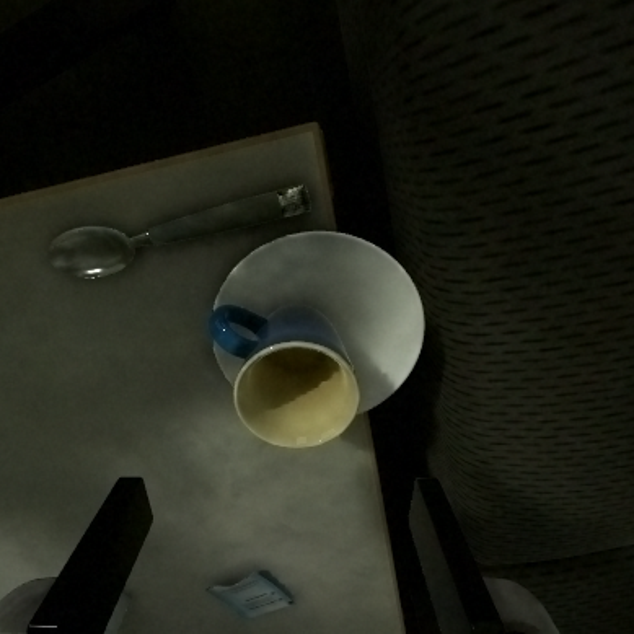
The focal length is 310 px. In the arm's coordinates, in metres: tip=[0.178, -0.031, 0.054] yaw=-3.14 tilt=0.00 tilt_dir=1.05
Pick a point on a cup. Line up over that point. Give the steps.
Cup: pixel (323, 396)
Spot straight below the gripper: (292, 338)
Offset right in the image ≈ 0.020 m
Offset up in the image ≈ -0.022 m
Image right, in the arm's axes = (cos(yaw), sin(yaw)) = (cos(-3.14), sin(-3.14)) = (-1.000, -0.002)
Image up, in the arm's axes = (-sin(yaw), cos(yaw)) = (0.002, -1.000)
Move = offset right × image right + offset up × image up = 0.020 × (-1.000, -0.002) + (-0.022) × (0.002, -1.000) = (-0.020, 0.022) m
Goal = tip + move = (0.178, -0.031) + (-0.020, 0.022) = (0.158, -0.009) m
Length of the move = √((-0.020)² + 0.022²) = 0.030 m
Lined up already (within 0.02 m)? 0.030 ≥ 0.02, so no
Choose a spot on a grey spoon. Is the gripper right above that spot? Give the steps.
Grey spoon: pixel (92, 259)
Spot straight below the gripper: (292, 338)
Offset right in the image ≈ -0.129 m
Offset up in the image ≈ 0.048 m
Image right, in the arm's axes = (cos(yaw), sin(yaw)) = (cos(-3.14), sin(-3.14)) = (-1.000, -0.002)
Image up, in the arm's axes = (-sin(yaw), cos(yaw)) = (0.002, -1.000)
Move = offset right × image right + offset up × image up = -0.129 × (-1.000, -0.002) + 0.048 × (0.002, -1.000) = (0.129, -0.048) m
Goal = tip + move = (0.178, -0.031) + (0.129, -0.048) = (0.307, -0.079) m
Length of the move = √(0.129² + (-0.048)²) = 0.138 m
Lined up (within 0.02 m)? 0.138 ≥ 0.02, so no
